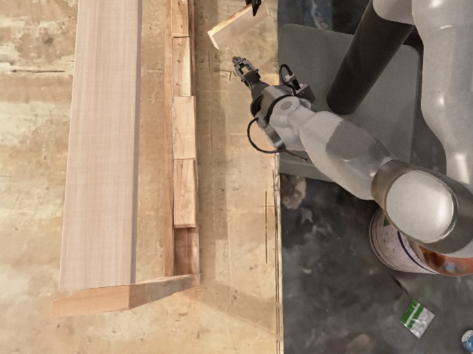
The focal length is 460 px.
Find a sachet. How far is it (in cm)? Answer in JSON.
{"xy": [415, 324], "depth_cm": 179.6}
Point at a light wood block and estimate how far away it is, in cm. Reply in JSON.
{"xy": [226, 30], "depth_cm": 111.9}
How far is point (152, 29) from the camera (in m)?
1.226
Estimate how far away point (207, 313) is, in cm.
104.3
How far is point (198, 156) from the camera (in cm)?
114.1
